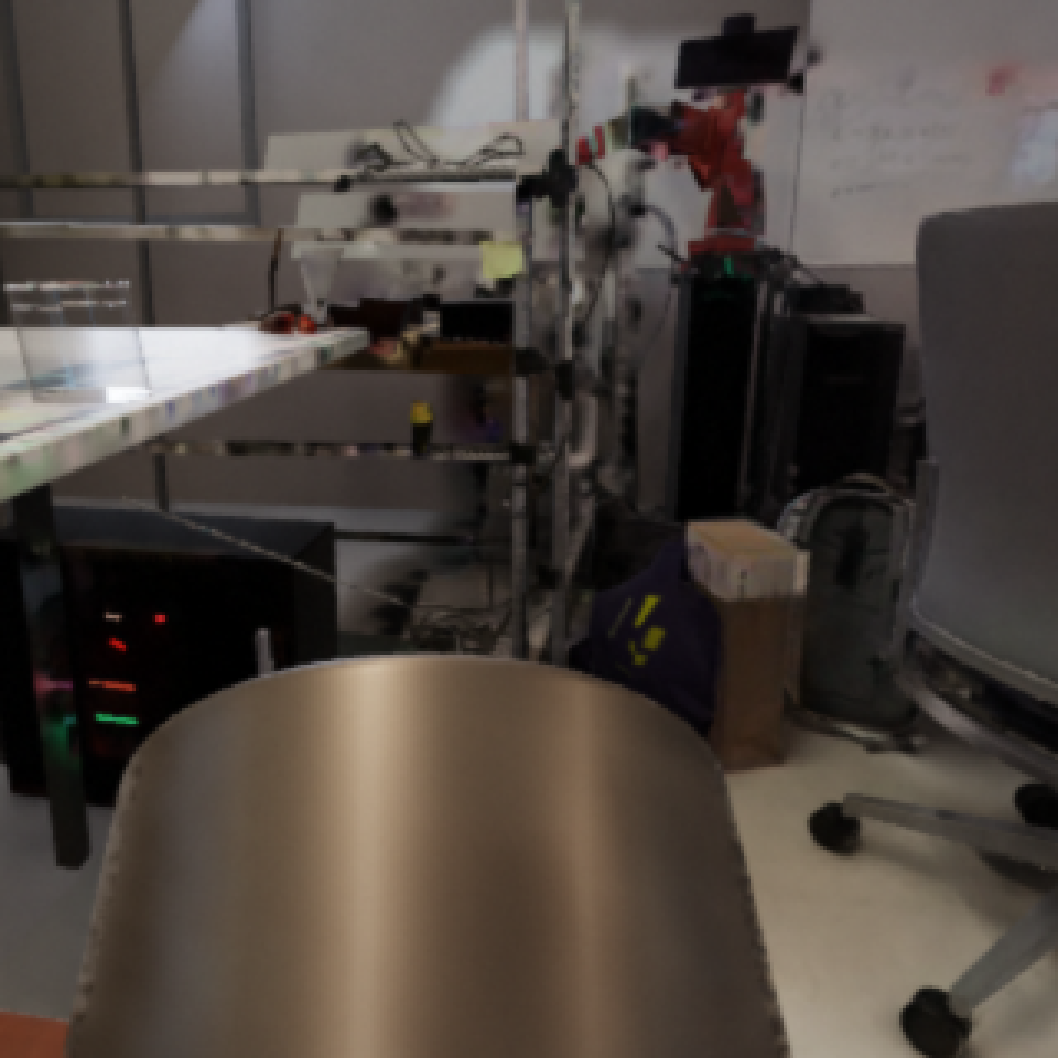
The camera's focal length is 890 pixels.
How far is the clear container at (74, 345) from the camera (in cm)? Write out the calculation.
Actual size: about 10.0 cm
Opposite edges: (65, 285), (92, 402)
Size in the image = sqrt((92 - 65)^2 + (402 - 285)^2) = 120 px
Depth = focal length * actual size / size in the image = 890 * 10.0 / 120 = 74.2 cm
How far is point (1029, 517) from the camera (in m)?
1.019
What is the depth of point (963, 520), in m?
1.116
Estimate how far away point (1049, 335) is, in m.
0.948
